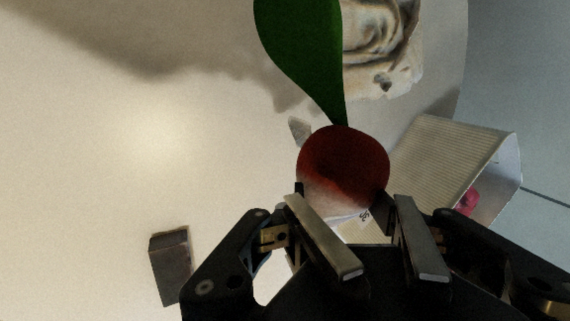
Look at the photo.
Q1. Depth to the point at (497, 100), please.
A1. 60.9 cm

Q2. farther from camera: the point at (231, 164) or the point at (276, 258)?
A2. the point at (276, 258)

Q3. How far into the scene is the plush radish at (325, 166), counting from the camera?
A3. 14.2 cm

Q4. please estimate depth for the point at (322, 255)
A4. 7.9 cm

Q5. does the point at (225, 113) sit further than 52 cm away from the lens
A5. no

Q6. Work out how far the point at (497, 100) is from the plush radish at (325, 166).
A6. 81.5 cm

Q7. What's the 3D distance the point at (225, 113) to the point at (231, 164)?
A7. 8.0 cm

